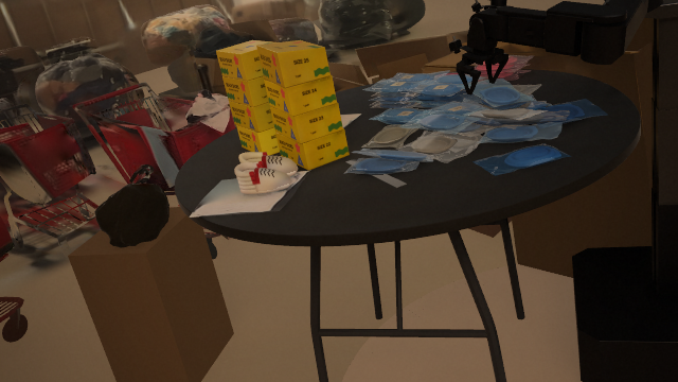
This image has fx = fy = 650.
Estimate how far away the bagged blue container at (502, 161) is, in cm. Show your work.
True span ≈ 20.0 cm
Opposite edges: (483, 168), (559, 149)
Apparent span = sqrt((559 - 483)^2 + (168 - 149)^2) = 78 px
Distance from the camera = focal length * true span / apparent span = 650 * 20.0 / 78 = 166.7 cm
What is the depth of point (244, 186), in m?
1.770
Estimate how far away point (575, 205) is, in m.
2.691
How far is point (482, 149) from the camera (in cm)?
178.5
